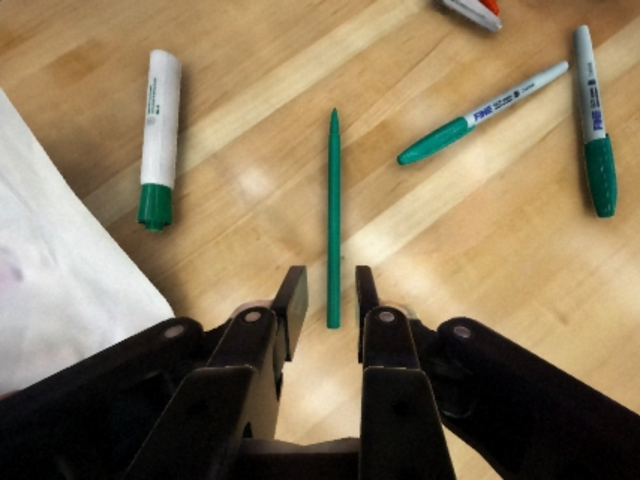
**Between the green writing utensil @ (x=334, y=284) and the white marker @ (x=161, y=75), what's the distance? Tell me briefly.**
The distance is about 176mm.

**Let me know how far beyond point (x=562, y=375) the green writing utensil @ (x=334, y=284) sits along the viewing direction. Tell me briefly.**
It's 105mm farther away.

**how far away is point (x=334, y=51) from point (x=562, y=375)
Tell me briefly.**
About 217mm.

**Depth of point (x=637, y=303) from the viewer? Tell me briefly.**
Approximately 132mm.

